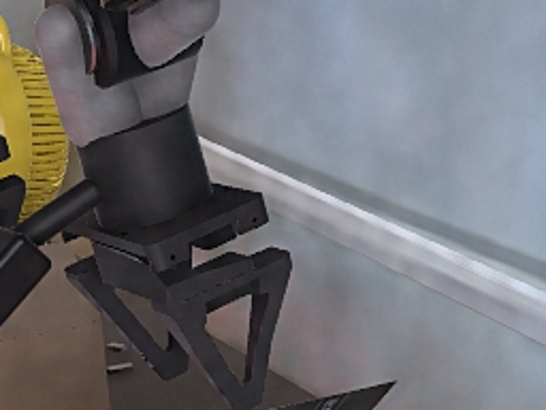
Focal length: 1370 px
the spot at (190, 302) range from camera (cm) = 61.2
the spot at (171, 11) depth (from camera) (cm) = 55.2
proximity winner the spot at (124, 349) vs the spot at (150, 221) = spot at (150, 221)
the spot at (150, 221) → the spot at (124, 349) length (cm) = 67.3
camera range to the spot at (52, 69) (cm) = 60.0
